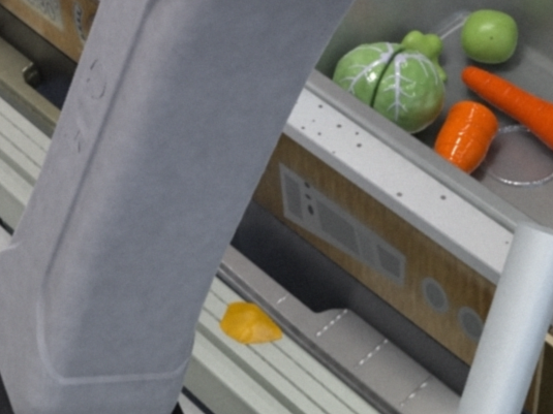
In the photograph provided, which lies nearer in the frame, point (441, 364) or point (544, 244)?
point (544, 244)

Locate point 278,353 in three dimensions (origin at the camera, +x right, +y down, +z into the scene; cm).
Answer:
(0.1, 6.9, 65.0)

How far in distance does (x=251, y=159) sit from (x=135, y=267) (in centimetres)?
4.9

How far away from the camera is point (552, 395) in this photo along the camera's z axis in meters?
0.69

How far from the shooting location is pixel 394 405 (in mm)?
796

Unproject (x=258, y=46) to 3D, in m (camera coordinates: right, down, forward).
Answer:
(-0.005, -0.043, 0.372)

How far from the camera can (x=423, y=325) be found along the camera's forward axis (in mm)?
785

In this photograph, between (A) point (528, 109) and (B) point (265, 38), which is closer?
(B) point (265, 38)

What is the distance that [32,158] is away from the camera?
748 mm

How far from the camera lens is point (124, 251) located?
1.341 feet

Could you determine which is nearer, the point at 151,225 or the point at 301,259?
the point at 151,225

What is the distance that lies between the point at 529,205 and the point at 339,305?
0.14 m

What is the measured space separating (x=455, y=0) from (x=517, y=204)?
6.67 inches

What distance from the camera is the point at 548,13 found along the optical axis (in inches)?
33.69

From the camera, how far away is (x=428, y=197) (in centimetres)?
71.8

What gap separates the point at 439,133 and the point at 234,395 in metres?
0.24

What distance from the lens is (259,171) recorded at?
0.41 meters
